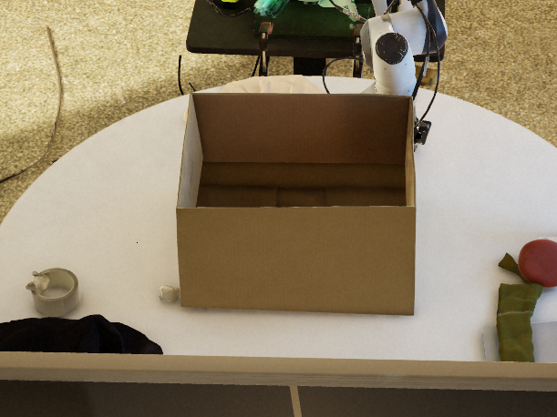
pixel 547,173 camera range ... 12.3 feet
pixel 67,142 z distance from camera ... 16.3 feet
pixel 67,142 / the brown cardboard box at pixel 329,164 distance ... 4.9 feet
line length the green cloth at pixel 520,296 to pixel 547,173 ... 1.3 feet
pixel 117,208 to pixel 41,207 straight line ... 0.5 feet
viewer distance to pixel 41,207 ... 12.1 feet
